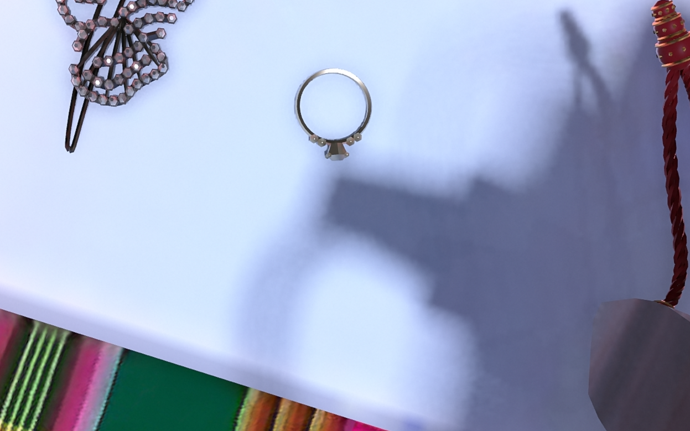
the beaded hairpin at (83, 35) depth (from camera): 18.2 centimeters
nearer to lens (the red cord bracelet at (672, 29) / the ring at (337, 147)): the red cord bracelet
point (480, 152) z-depth: 20.2 centimeters
range to point (99, 102): 18.4 centimeters
